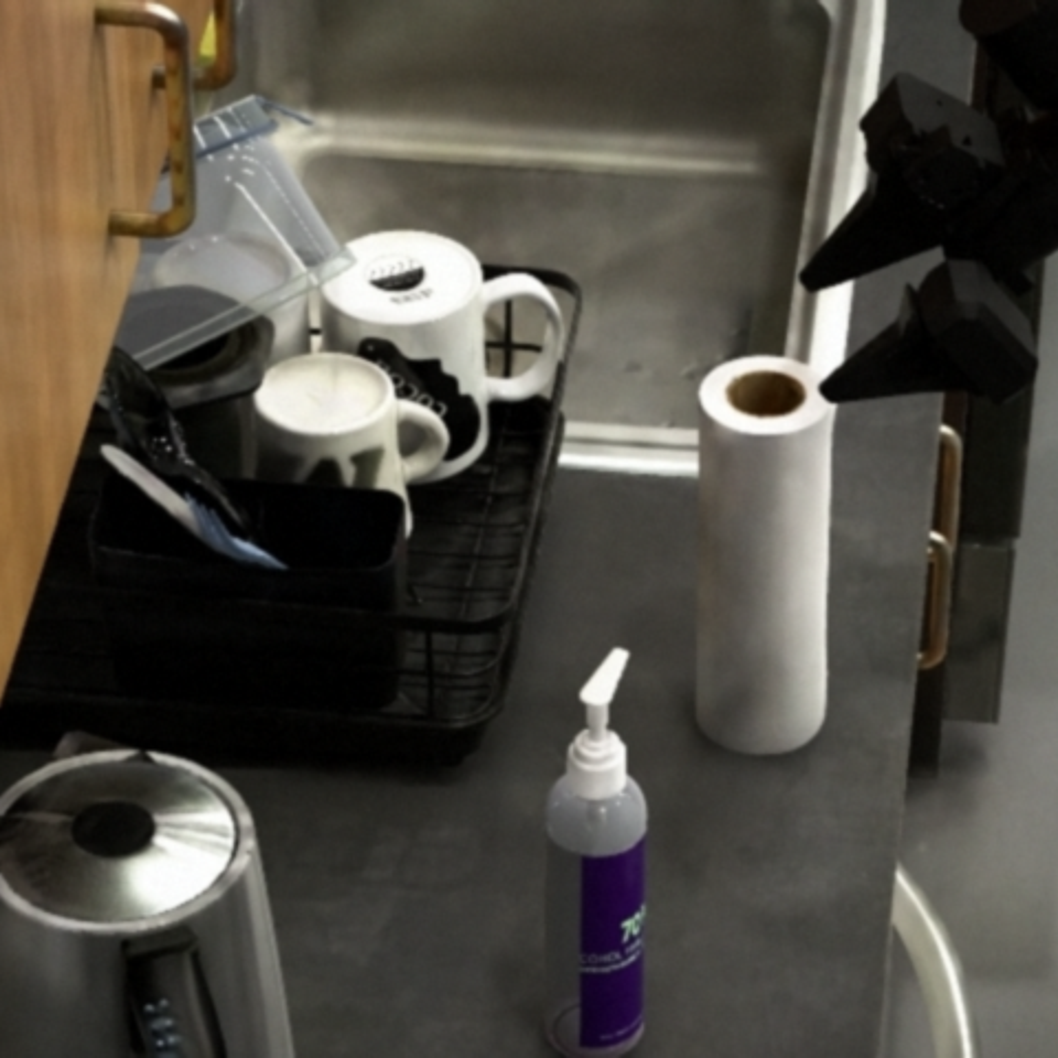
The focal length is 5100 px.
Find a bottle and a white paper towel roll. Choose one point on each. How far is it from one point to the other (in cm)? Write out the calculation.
Bottle: pixel (605, 970), depth: about 238.6 cm
White paper towel roll: pixel (759, 444), depth: about 248.1 cm
Difference in the image plane: about 25.9 cm
Depth difference = 248.1 - 238.6 = 9.5 cm
Total distance = sqrt(difference in the image plane^2 + depth difference^2) = sqrt(25.9^2 + 9.5^2) = 27.6 cm
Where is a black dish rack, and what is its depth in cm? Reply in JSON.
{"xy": [58, 594], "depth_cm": 250.5}
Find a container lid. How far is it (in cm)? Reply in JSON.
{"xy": [243, 115], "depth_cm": 258.3}
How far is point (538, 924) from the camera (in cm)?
249.9
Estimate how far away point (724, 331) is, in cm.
311.6
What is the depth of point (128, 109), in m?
2.014
